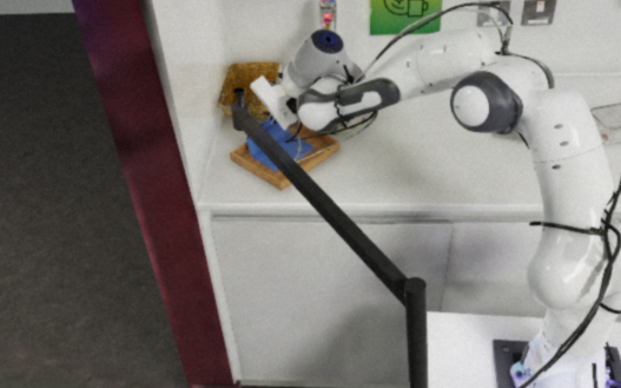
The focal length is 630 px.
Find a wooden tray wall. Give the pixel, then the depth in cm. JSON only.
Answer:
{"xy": [256, 170], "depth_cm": 159.4}

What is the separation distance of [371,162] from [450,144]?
0.221m

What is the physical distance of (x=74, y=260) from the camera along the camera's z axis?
266.3cm

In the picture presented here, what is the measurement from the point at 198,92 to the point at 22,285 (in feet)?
4.894

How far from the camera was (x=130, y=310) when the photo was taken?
2447 millimetres

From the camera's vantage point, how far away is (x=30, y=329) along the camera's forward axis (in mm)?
2397

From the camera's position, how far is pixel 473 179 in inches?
61.76

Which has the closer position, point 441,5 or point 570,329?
point 570,329

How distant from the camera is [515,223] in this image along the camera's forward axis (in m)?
1.537

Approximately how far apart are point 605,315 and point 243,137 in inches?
39.69

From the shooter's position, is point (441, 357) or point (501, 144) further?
point (501, 144)

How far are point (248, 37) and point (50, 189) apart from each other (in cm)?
163.2

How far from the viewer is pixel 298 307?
1.790 meters

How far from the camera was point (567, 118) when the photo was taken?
39.70 inches

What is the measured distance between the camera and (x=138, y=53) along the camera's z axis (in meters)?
1.270

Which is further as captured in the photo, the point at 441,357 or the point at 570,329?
the point at 441,357

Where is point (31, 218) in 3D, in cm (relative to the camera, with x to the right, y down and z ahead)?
(-128.3, 11.4, 287.0)

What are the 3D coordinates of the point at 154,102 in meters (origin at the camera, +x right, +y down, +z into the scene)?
(-0.334, -0.197, 1.346)
